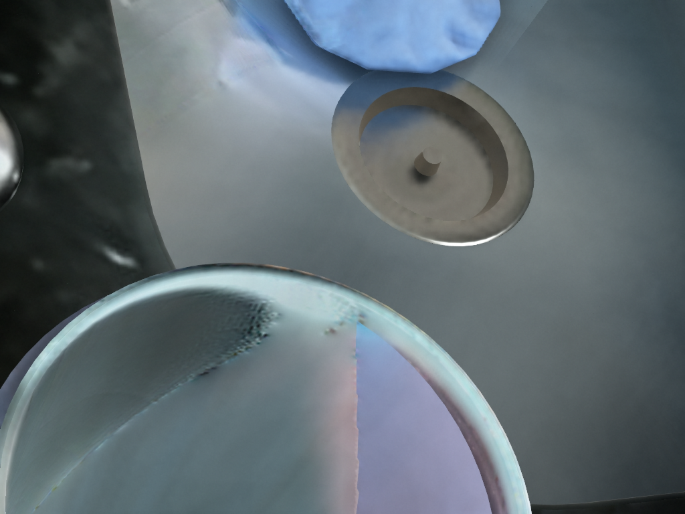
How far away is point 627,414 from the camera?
0.571 meters

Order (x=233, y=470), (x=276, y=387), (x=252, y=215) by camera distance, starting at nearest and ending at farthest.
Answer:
(x=276, y=387)
(x=233, y=470)
(x=252, y=215)

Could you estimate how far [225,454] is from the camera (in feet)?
0.896

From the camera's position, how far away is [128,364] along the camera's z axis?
0.240 m

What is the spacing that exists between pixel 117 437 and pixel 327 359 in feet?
0.134

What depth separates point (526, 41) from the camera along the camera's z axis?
652 mm

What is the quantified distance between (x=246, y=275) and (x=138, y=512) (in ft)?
0.255

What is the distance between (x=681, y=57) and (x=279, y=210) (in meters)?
0.210

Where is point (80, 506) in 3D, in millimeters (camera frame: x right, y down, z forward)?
(-46, 44, 279)

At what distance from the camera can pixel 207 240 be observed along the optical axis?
1.806 ft

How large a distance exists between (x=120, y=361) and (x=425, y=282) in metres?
0.342

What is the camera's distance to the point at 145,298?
22.5 cm

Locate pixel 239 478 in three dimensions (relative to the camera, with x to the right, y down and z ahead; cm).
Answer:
(-1.8, 3.9, 27.8)

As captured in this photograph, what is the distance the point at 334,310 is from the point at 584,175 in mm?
402

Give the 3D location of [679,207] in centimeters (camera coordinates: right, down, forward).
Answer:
(13.6, -2.0, 63.1)

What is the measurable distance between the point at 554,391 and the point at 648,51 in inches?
7.09

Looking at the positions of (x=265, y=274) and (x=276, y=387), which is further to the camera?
(x=276, y=387)

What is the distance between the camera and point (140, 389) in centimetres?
25.0

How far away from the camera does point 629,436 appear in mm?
566

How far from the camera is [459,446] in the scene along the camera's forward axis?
23.4 cm

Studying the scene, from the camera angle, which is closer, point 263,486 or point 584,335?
point 263,486

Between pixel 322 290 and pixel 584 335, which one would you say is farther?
pixel 584 335

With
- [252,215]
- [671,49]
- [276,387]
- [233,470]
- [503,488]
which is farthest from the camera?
[671,49]
